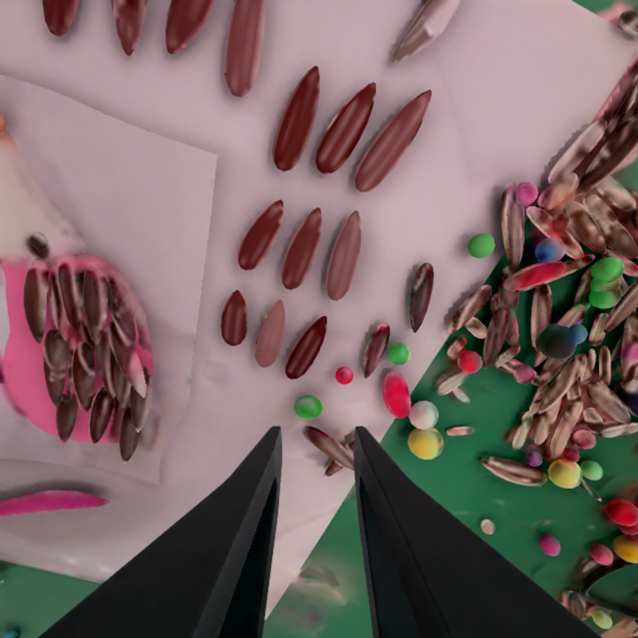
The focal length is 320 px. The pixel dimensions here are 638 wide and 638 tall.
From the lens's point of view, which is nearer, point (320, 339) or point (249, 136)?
point (249, 136)

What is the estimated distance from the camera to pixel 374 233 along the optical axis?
4.18 inches

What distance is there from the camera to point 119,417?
126 mm

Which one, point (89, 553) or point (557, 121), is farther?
point (89, 553)

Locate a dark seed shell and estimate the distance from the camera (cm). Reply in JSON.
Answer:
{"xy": [381, 339], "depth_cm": 11.5}

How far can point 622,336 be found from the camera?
0.384 ft

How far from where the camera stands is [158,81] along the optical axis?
90 mm

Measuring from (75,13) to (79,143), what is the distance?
3.0 cm

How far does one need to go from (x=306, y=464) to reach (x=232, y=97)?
0.461 ft

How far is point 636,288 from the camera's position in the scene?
107mm

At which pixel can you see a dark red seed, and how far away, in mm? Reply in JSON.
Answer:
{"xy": [325, 161], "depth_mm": 94}

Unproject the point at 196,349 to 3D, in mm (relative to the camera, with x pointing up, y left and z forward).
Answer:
(-12, 47, 122)

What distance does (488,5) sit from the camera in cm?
8.4

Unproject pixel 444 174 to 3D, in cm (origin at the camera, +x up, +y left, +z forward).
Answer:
(4.5, -3.9, 10.0)

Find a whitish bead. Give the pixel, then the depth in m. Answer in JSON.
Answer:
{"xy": [426, 415], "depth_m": 0.123}

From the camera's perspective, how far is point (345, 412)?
5.25 inches

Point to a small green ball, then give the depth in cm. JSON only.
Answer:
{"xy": [483, 246], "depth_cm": 9.9}

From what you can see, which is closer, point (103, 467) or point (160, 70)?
point (160, 70)

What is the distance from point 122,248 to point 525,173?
132mm

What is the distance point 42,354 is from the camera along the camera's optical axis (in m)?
0.116

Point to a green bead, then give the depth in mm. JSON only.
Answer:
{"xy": [306, 406], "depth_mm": 122}

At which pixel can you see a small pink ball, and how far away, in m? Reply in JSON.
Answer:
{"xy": [526, 192], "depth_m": 0.095}

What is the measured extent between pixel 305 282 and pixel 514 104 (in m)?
0.081
